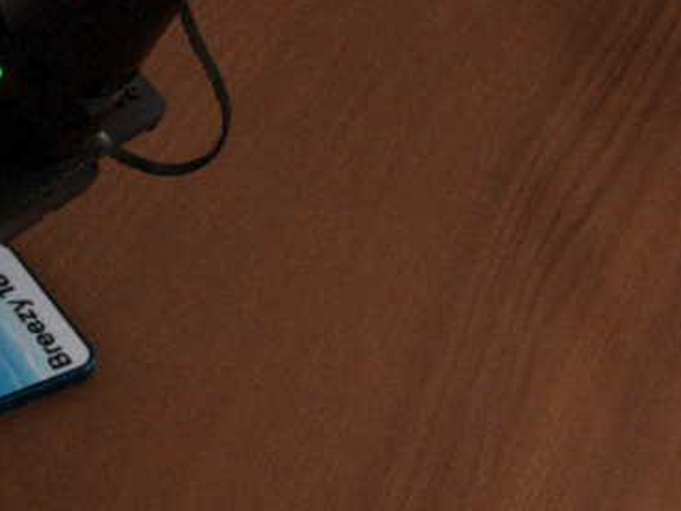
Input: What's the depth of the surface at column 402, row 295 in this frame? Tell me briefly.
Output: The surface at column 402, row 295 sits about 0.894 meters away.
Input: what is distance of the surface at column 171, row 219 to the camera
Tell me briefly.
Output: 0.906 meters.
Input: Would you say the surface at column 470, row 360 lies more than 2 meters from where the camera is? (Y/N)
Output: N
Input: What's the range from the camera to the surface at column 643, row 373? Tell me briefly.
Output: Its depth is about 0.883 meters.
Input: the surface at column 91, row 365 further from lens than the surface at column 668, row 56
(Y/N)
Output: N
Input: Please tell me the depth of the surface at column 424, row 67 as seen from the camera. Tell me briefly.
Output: Looks like 1.005 meters.
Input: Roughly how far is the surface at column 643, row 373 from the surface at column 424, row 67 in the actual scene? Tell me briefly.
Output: Roughly 0.197 meters in a straight line.
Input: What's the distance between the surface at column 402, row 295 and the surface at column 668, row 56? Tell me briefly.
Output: roughly 0.223 meters
